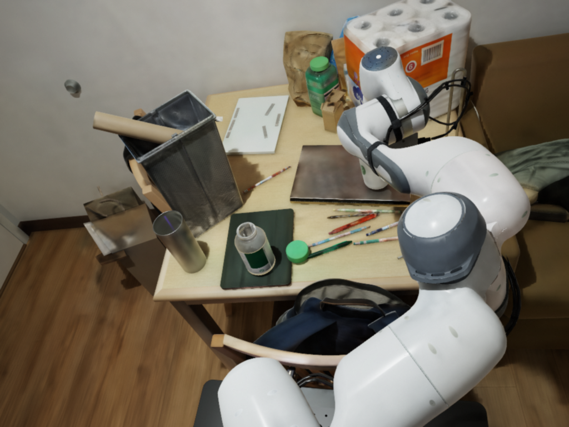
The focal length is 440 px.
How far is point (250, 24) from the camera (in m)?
1.518
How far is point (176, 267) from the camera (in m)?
1.251
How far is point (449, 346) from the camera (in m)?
0.468
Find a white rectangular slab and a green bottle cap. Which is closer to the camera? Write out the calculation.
White rectangular slab: pixel (263, 114), depth ≈ 158.9 cm
Green bottle cap: pixel (295, 253), depth ≈ 115.7 cm
Depths: 115.7 < 158.9
Answer: green bottle cap
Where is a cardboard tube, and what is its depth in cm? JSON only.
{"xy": [144, 132], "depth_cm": 107.7}
